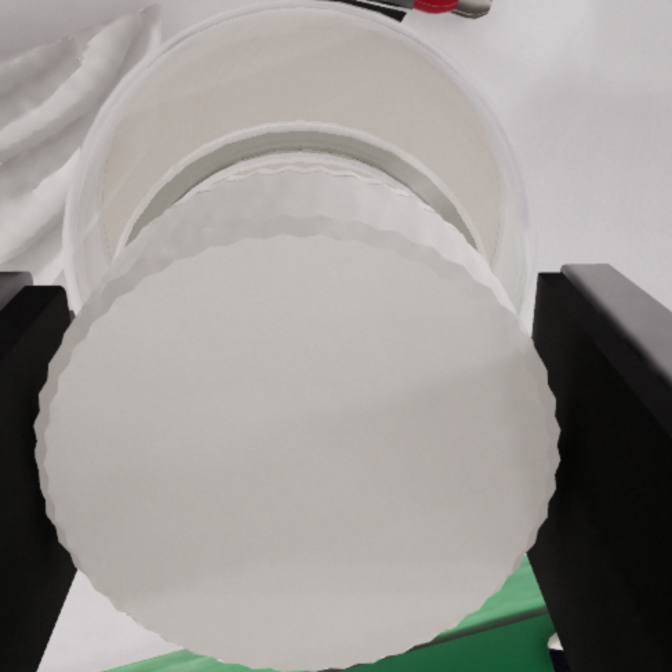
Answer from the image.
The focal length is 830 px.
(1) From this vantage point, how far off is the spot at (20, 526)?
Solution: It's about 56 millimetres away.
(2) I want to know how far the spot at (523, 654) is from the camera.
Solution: Maybe 358 millimetres.
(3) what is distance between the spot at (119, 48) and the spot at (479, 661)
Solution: Roughly 283 millimetres.
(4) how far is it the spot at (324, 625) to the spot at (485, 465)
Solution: Around 19 millimetres, point to point.
